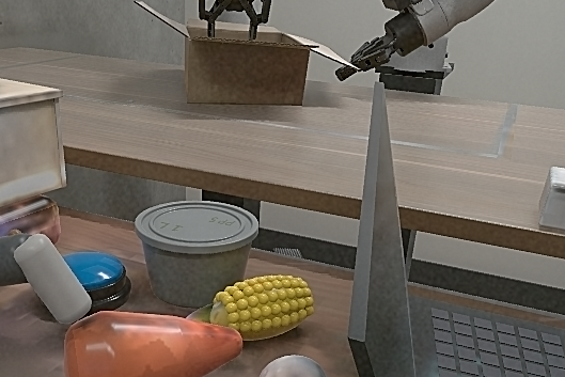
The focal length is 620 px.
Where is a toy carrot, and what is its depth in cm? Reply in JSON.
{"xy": [134, 361], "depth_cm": 41.0}
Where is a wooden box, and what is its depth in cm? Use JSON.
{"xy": [16, 120], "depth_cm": 63.2}
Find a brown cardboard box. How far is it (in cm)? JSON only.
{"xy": [215, 74], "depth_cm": 106.9}
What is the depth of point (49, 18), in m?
1.752
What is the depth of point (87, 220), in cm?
77.9
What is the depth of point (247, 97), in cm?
109.5
